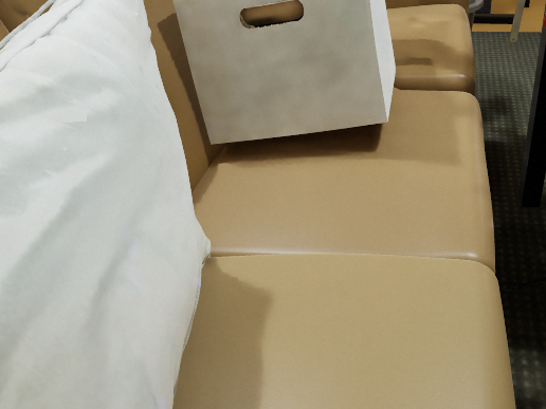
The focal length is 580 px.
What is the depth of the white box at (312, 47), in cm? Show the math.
Actual size: about 36.6 cm
Opposite edges: (191, 71), (390, 32)
Size in the image = sqrt((390 - 191)^2 + (71 - 32)^2) = 203 px
Depth = focal length * actual size / size in the image = 580 * 36.6 / 203 = 104.6 cm
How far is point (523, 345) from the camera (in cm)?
123.7
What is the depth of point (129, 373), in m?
0.438
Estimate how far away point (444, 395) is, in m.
0.572
